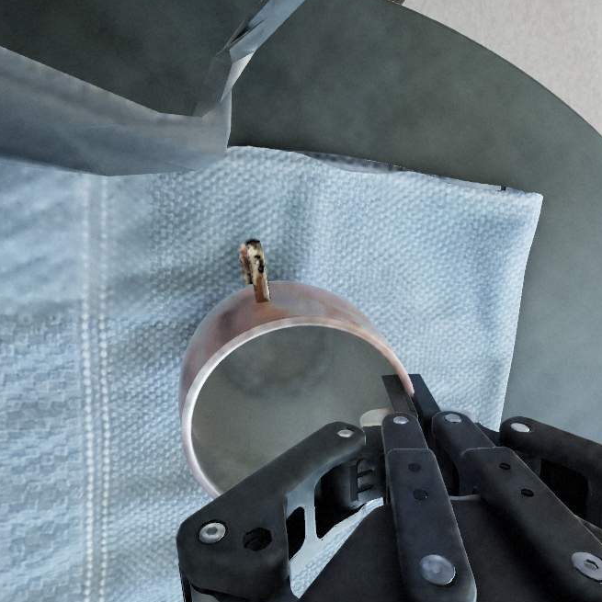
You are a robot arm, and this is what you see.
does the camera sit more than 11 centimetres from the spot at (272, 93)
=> Yes
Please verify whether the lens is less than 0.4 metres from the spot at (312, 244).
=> Yes
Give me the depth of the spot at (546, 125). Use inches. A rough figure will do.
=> Around 10 inches.
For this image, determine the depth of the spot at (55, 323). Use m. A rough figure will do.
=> I'd estimate 0.21 metres.
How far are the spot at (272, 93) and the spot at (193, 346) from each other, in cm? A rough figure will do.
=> Roughly 15 centimetres in a straight line.
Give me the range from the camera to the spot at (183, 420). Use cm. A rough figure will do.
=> It's 14 centimetres away.
